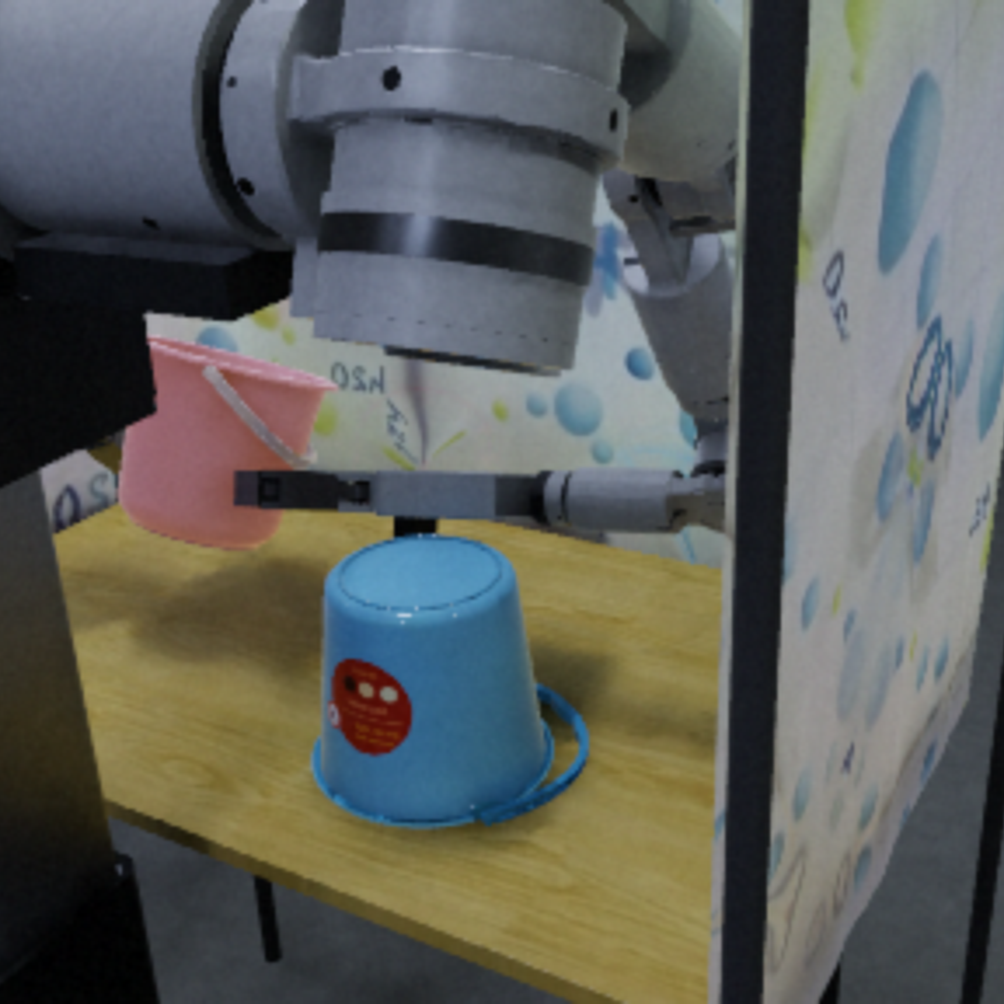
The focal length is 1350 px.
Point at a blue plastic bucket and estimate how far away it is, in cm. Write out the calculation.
Location: (454, 712)
Opposite edges: (449, 536), (449, 826)
Size in pixels = 826 − 536 = 290 px
Real size ≈ 23.1 cm
Depth = focal length × real size ÷ size in pixels = 1350 × 23.1 ÷ 290 = 107.5 cm
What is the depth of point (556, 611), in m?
1.350
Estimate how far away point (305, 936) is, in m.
2.013
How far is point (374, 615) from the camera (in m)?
1.006
